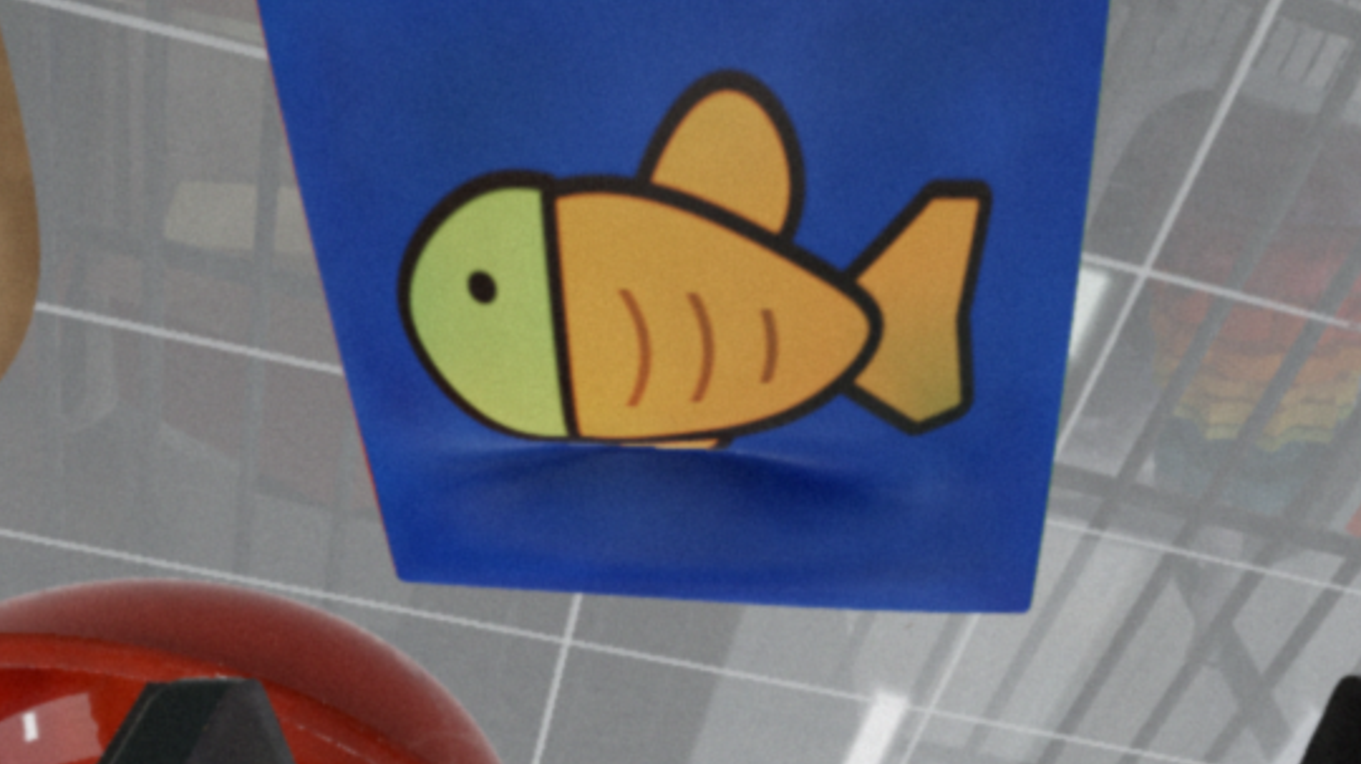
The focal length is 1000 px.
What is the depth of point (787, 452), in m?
0.102
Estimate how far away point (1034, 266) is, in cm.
9.8
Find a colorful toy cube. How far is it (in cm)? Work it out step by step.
Pixel: (689, 271)
Endpoints: (303, 211), (1088, 211)
Apparent size = 1088 - 303 = 785 px
Physical size ~ 7.6 cm
Depth = focal length * physical size / apparent size = 1000 * 7.6 / 785 = 9.7 cm
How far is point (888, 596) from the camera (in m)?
0.115
